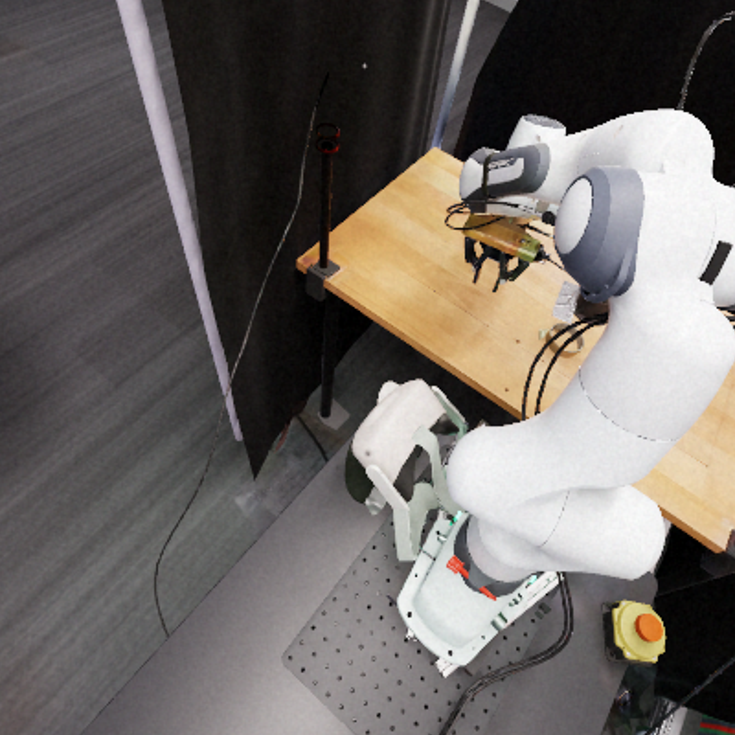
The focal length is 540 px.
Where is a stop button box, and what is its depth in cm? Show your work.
Pixel: (642, 642)
Edges: (604, 633), (665, 633)
Size in pixels = 665 - 604 = 61 px
True size ≈ 9.9 cm
Distance = focal length * true size / size in pixels = 540 * 9.9 / 61 = 87.6 cm
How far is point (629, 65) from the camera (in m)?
1.370
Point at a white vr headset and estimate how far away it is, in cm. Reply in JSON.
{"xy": [410, 414], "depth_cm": 86.2}
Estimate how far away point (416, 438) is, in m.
0.855
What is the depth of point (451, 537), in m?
0.843
